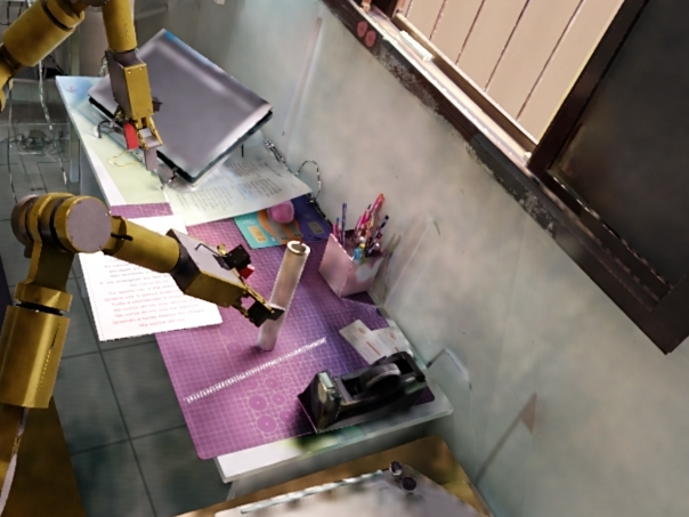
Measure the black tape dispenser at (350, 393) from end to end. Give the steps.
Actual size ≈ 21.0 cm
Edges: (302, 406), (425, 375)
Size in pixels = √((425 − 302)² + (406 − 375)²) = 127 px
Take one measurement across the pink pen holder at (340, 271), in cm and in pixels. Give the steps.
Actual size ≈ 10.9 cm
Edges: (323, 255), (376, 272)
Size in pixels = √((376 − 323)² + (272 − 255)²) = 56 px
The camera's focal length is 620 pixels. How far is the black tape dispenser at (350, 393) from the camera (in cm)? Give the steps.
Depth = focal length × actual size ÷ size in pixels = 620 × 21.0 ÷ 127 = 102.5 cm
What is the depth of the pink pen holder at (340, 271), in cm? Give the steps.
Depth = focal length × actual size ÷ size in pixels = 620 × 10.9 ÷ 56 = 120.7 cm
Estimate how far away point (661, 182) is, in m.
0.770
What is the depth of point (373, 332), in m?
1.192
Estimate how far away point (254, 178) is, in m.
1.405
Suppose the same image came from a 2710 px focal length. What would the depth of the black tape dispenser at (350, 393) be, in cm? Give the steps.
Depth = focal length × actual size ÷ size in pixels = 2710 × 21.0 ÷ 127 = 448.1 cm
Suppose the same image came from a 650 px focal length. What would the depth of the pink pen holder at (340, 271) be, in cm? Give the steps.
Depth = focal length × actual size ÷ size in pixels = 650 × 10.9 ÷ 56 = 126.5 cm
